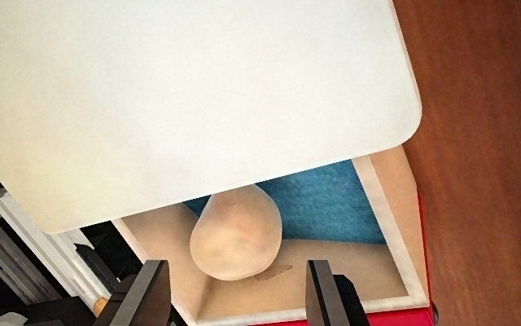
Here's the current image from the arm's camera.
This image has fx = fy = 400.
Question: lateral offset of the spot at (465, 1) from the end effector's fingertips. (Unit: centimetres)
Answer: right: 9.4 cm

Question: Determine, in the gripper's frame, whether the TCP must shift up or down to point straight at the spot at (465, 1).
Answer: up

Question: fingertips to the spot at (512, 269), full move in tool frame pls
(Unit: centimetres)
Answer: right: 15.2 cm, down: 4.2 cm, forward: 8.3 cm

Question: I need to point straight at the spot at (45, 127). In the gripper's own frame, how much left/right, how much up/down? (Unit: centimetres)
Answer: left: 6.2 cm, up: 5.5 cm

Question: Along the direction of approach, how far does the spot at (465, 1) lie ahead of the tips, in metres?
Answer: 0.061 m

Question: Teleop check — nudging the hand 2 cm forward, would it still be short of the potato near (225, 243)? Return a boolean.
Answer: true

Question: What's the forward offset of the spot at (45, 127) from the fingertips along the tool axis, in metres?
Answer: 0.008 m

